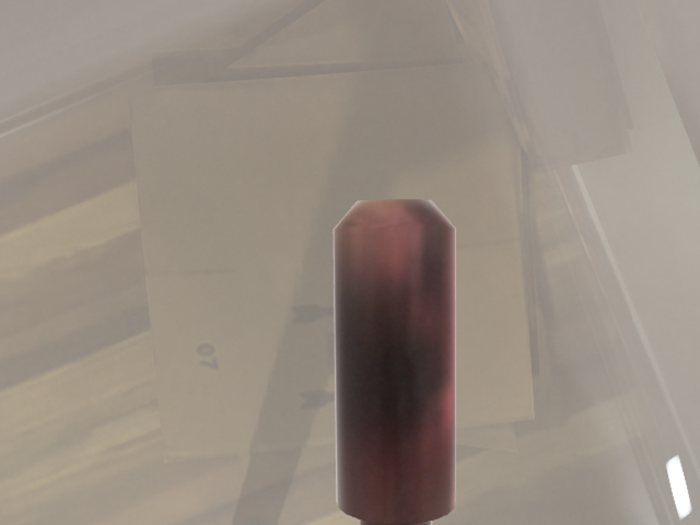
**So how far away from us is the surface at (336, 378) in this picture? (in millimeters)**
It's 81 mm away.

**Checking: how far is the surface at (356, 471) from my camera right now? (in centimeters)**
Approximately 7.8 cm.

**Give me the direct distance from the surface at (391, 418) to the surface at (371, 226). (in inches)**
roughly 0.8 in

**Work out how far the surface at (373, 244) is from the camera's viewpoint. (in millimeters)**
76 mm, roughly.

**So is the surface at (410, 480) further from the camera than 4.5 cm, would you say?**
yep

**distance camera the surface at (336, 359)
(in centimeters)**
The depth is 8.1 cm.

